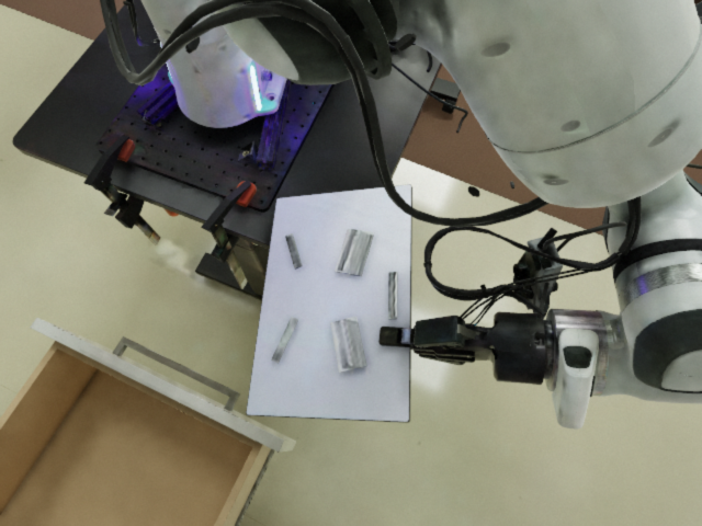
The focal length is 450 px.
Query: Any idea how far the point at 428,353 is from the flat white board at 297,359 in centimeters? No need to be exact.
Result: A straight line from the point at 428,353 to the flat white board at 297,359 would be 16 centimeters long.
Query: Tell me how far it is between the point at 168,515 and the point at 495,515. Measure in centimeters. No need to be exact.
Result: The segment joining the point at 168,515 and the point at 495,515 has a length of 85 centimeters.
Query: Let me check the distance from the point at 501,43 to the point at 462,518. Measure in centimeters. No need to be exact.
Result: The distance separating the point at 501,43 and the point at 462,518 is roughly 130 centimeters.
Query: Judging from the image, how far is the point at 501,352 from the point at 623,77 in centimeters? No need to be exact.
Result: The 3D distance between the point at 501,352 and the point at 623,77 comes to 32 centimeters.
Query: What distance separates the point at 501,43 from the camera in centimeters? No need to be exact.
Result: The depth of the point at 501,43 is 20 centimeters.
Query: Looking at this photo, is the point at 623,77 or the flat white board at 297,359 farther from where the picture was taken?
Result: Of the point at 623,77 and the flat white board at 297,359, the one sitting further away is the flat white board at 297,359.
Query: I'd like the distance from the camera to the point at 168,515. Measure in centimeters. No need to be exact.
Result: The point at 168,515 appears at a camera distance of 80 centimeters.
